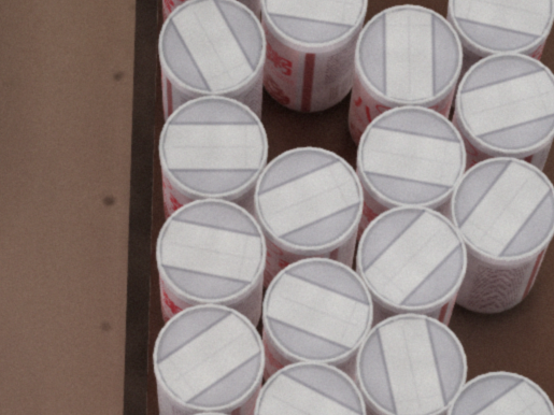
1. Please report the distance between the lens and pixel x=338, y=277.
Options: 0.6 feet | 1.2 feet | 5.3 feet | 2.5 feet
5.3 feet
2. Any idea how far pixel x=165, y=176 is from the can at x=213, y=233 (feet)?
0.2 feet
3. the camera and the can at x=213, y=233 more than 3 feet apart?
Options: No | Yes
Yes
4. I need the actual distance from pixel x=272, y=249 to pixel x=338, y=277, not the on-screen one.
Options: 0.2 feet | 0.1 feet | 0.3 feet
0.2 feet
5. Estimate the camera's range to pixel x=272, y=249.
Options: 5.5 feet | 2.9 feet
5.5 feet
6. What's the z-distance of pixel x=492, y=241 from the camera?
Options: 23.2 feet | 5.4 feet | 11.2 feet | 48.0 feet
5.4 feet
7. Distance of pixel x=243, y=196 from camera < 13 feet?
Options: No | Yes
Yes
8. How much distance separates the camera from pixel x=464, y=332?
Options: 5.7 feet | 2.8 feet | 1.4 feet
5.7 feet
